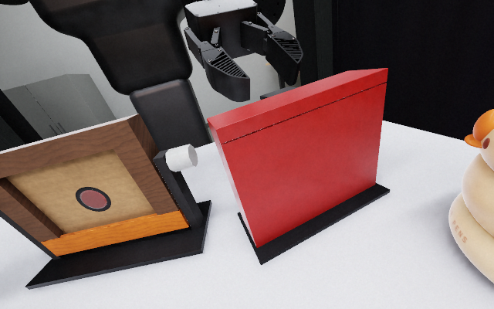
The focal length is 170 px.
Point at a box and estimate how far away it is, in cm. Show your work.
Pixel: (327, 160)
Opposite edges: (295, 87), (338, 221)
Size in the image = √((338 − 295)² + (221 − 87)²) = 141 px
True size ≈ 12.8 cm
Depth = focal length × true size / size in the image = 170 × 12.8 / 141 = 15.4 cm
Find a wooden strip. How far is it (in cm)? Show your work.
Pixel: (96, 241)
Opposite edges: (47, 247), (185, 217)
Size in the image = √((185 − 47)² + (247 − 217)²) = 141 px
True size ≈ 15.9 cm
Depth = focal length × true size / size in the image = 170 × 15.9 / 141 = 19.2 cm
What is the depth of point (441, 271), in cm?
11.5
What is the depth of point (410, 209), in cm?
15.7
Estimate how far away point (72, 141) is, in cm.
13.8
